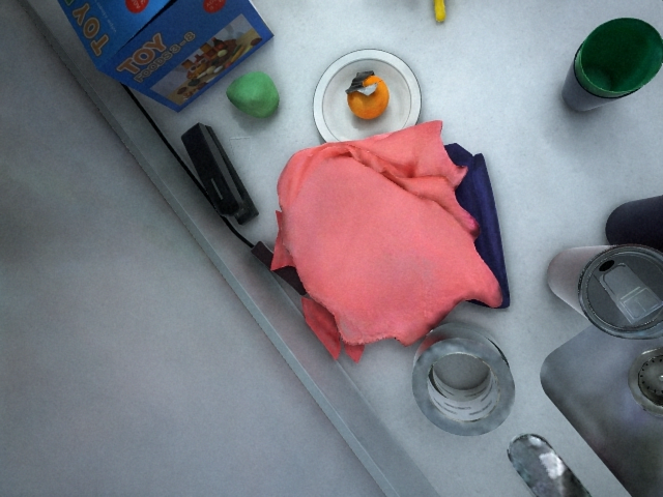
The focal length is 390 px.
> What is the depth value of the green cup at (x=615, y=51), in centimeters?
45.6 centimetres
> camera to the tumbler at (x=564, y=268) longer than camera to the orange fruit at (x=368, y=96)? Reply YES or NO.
NO
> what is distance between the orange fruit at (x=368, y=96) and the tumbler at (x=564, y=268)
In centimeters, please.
32.1 centimetres
